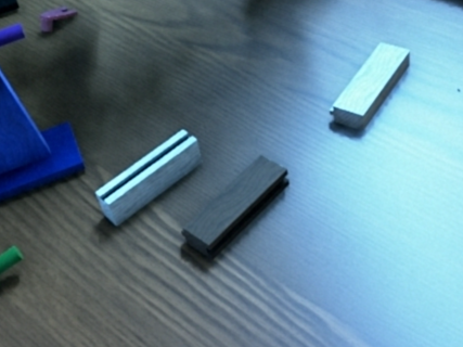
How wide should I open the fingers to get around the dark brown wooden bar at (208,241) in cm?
3.5 centimetres

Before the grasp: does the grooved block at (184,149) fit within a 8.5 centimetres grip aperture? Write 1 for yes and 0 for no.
1

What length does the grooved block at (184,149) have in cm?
10.4 centimetres

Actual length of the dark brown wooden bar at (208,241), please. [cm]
10.3 centimetres

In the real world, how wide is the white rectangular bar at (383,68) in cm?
3.4 centimetres

